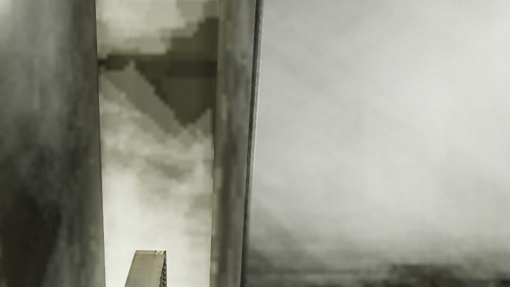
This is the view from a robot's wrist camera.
Distance from the claw tips to point (125, 265) is estimated at 16.2cm.
